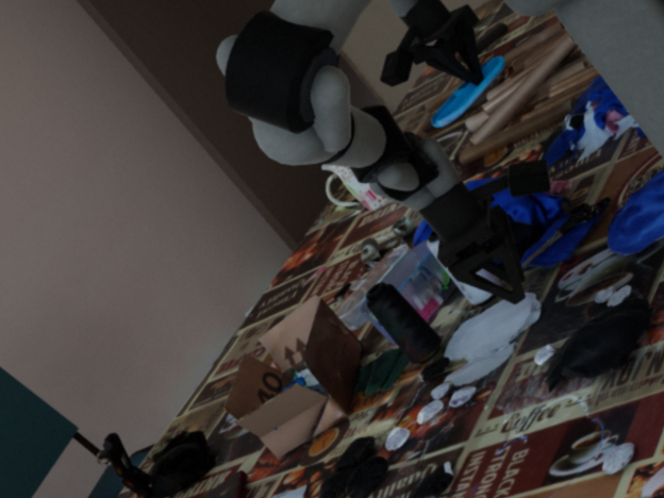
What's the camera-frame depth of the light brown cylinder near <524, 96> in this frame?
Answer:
2.3 m.
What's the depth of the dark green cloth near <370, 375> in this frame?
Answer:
1.9 m.
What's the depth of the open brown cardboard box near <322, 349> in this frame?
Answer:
1.9 m.
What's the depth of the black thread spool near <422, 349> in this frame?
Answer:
1.8 m.
